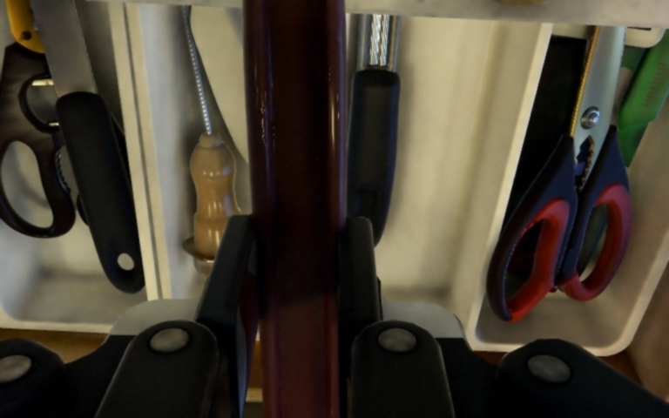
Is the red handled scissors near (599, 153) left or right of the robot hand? Right, I think.
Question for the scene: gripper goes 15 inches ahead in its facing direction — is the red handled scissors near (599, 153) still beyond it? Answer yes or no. no
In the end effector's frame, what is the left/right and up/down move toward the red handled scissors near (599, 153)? Move the gripper 5.8 inches right and 1.6 inches down.
